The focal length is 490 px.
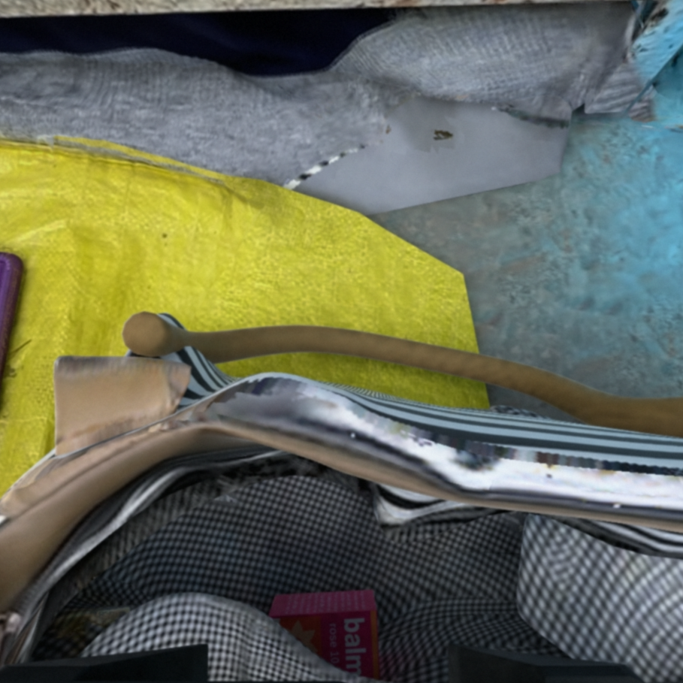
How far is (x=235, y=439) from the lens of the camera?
11.7 cm

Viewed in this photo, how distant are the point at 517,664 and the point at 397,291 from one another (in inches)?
10.98

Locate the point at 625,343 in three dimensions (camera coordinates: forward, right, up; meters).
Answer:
(0.355, 0.208, -0.002)

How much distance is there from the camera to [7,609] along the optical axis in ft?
0.447

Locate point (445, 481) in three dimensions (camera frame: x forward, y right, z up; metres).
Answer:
(0.103, 0.022, -0.030)

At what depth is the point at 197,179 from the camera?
0.365m

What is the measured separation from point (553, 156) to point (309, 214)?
7.37 inches

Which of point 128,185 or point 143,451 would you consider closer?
point 143,451

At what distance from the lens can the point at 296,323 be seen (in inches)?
13.95

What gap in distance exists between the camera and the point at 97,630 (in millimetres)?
204

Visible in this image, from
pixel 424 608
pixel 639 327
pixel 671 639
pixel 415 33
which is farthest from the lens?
pixel 639 327

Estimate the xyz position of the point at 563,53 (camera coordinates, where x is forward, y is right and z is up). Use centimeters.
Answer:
(32.1, 14.5, 18.7)

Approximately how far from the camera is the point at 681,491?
0.326 ft

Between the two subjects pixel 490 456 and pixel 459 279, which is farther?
pixel 459 279

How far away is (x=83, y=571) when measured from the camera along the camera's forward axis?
138mm

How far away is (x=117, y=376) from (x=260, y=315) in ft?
0.738

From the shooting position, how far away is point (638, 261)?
36.2cm

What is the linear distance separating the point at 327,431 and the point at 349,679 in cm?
12.2

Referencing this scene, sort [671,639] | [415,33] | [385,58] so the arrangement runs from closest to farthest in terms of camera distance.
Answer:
[671,639]
[415,33]
[385,58]

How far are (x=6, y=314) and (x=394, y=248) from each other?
27.7 centimetres

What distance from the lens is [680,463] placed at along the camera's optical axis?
10.7cm

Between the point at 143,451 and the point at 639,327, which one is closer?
the point at 143,451

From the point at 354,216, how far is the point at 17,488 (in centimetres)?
28.5
